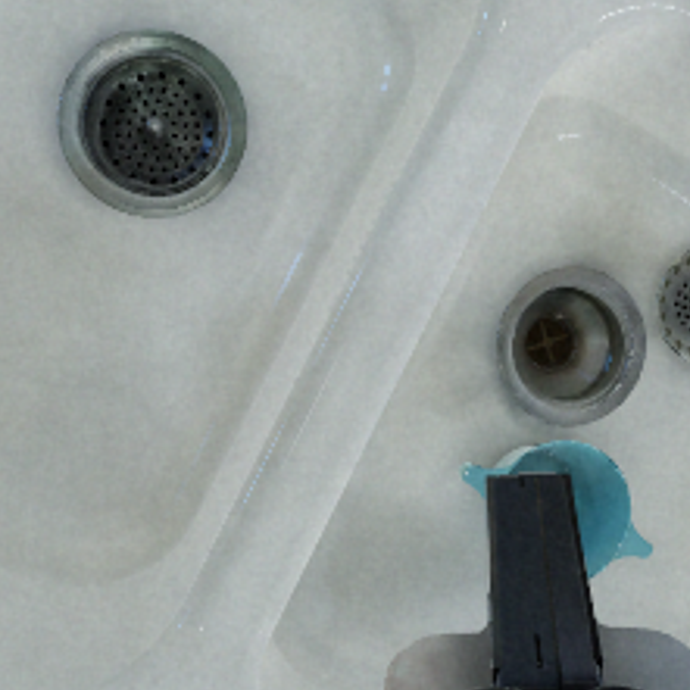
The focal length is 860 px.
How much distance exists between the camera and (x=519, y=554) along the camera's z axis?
104mm

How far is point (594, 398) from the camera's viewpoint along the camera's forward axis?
616 mm

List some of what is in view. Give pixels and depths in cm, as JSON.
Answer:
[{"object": "sink strainer", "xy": [685, 329], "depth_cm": 61.1}]

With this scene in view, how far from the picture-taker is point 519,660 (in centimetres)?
9.0

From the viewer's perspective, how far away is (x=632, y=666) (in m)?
0.091

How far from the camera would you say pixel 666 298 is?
0.606 metres

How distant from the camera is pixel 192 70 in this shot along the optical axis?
0.567m

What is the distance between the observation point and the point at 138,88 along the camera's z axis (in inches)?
22.84
